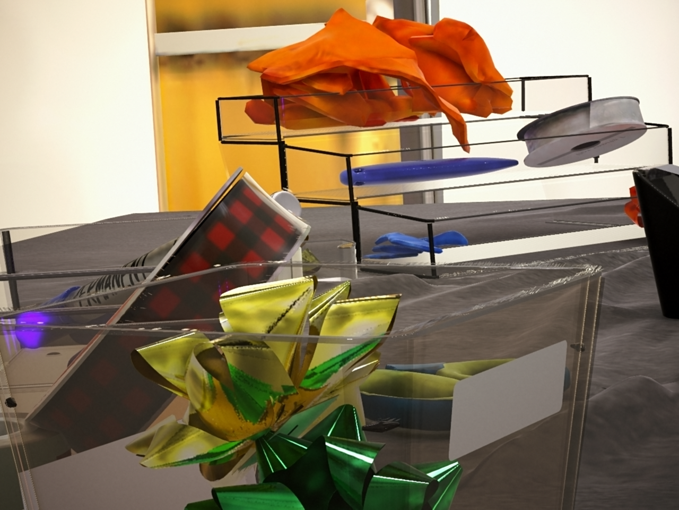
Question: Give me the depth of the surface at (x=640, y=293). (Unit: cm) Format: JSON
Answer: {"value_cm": 91.2}

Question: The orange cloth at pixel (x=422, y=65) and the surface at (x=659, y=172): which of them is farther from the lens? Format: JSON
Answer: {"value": "orange cloth at pixel (x=422, y=65)"}

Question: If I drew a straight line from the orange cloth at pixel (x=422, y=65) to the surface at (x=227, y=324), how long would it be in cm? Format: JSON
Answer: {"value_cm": 81.1}

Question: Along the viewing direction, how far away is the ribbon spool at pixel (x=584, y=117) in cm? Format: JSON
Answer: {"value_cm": 115.4}

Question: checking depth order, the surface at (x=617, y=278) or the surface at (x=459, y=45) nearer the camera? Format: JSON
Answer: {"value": "surface at (x=617, y=278)"}

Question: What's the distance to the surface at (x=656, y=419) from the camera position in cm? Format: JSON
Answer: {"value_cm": 60.3}

